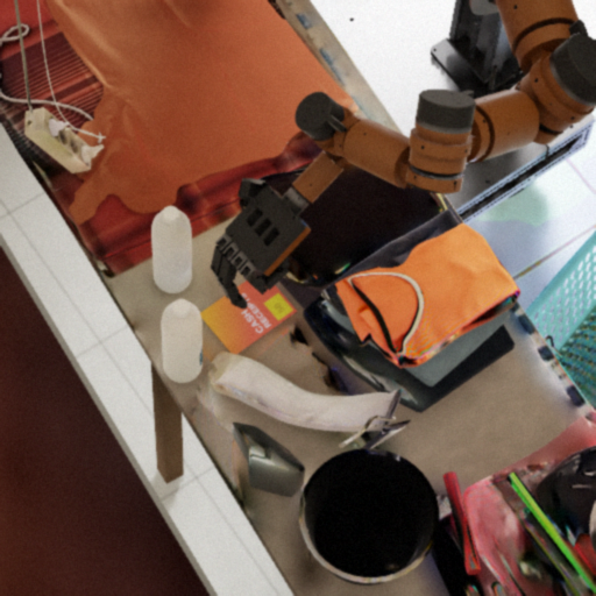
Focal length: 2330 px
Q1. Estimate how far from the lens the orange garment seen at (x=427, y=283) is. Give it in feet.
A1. 14.2

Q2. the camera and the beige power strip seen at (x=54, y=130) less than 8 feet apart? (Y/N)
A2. N

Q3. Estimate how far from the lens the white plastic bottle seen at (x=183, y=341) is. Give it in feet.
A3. 14.0

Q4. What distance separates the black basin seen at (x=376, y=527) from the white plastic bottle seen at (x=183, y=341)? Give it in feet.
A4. 1.7

